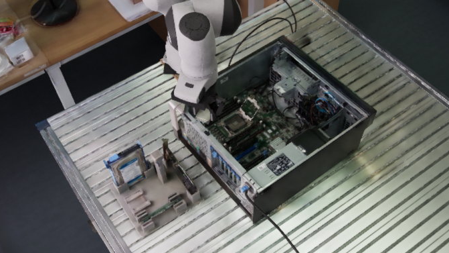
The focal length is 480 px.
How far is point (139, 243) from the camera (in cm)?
139.6
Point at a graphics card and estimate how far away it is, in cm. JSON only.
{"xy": [182, 171], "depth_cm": 142.7}
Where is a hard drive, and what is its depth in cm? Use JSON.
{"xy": [126, 165], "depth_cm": 140.0}
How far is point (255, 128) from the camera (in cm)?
153.7
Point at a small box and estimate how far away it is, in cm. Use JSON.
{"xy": [17, 49], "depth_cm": 190.0}
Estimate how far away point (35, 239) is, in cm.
232.4
